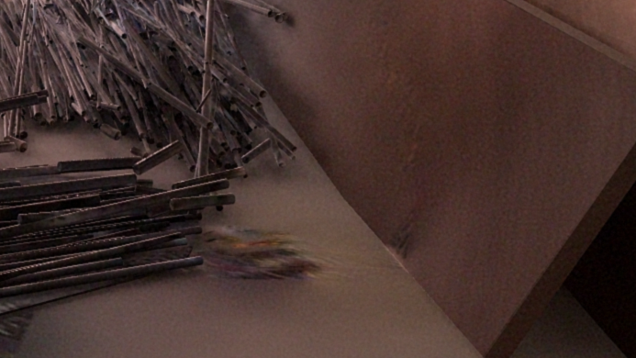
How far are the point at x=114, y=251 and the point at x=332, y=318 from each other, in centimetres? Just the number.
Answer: 7.9
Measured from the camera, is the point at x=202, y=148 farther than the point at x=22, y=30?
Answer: no
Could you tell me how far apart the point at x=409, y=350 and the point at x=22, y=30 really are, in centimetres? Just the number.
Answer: 30.7
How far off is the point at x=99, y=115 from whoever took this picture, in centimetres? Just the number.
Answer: 49.5
